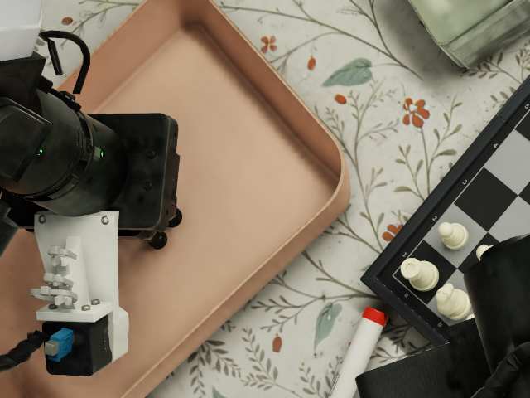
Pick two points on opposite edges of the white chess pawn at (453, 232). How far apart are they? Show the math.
Real size ≈ 1.5 cm
Edge pixels: (453, 223), (453, 249)
Size in the image = 249 − 223 = 26 px
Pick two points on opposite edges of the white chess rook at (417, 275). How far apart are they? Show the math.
Real size ≈ 1.6 cm
Edge pixels: (410, 283), (430, 262)
Size in the image = √((430 − 410)² + (283 − 262)²) = 29 px
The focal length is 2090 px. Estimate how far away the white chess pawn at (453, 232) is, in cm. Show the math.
Distance = focal length × real size ÷ size in the image = 2090 × 1.5 ÷ 26 = 120.6 cm
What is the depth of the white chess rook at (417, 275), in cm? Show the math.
Distance = focal length × real size ÷ size in the image = 2090 × 1.6 ÷ 29 = 115.3 cm
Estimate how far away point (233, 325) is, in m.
1.27
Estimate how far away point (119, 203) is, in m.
1.18
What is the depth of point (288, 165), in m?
1.28
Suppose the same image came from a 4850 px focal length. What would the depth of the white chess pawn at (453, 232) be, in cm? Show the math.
Distance = focal length × real size ÷ size in the image = 4850 × 1.5 ÷ 26 = 279.8 cm
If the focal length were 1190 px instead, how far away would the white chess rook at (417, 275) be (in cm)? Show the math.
Distance = focal length × real size ÷ size in the image = 1190 × 1.6 ÷ 29 = 65.7 cm
